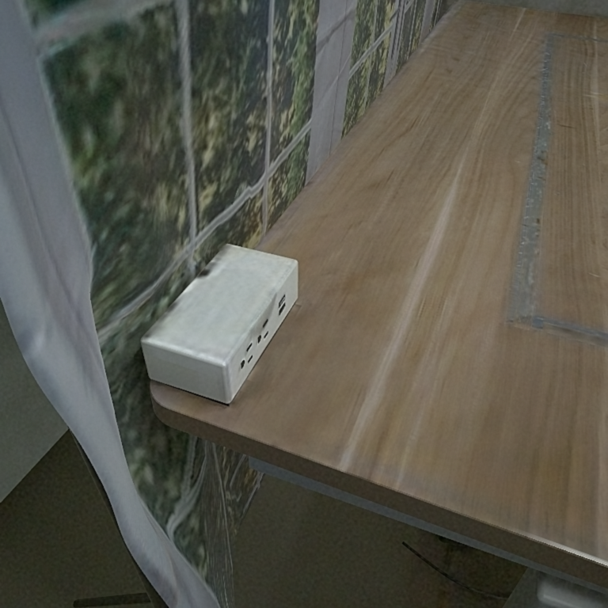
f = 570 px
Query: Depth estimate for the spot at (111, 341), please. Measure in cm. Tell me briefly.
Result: In camera coordinates, the spot at (111, 341) has a depth of 42.2 cm.
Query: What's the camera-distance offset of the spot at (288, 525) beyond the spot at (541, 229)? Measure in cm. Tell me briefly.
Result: Measured from the camera, the spot at (288, 525) sits behind the spot at (541, 229) by 64.1 cm.
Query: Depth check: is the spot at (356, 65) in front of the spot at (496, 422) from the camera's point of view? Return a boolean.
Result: false
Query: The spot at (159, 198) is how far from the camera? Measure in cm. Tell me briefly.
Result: The camera sees the spot at (159, 198) at a depth of 38.6 cm.
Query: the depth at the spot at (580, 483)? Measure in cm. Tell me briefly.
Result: The spot at (580, 483) sits 39.3 cm from the camera.
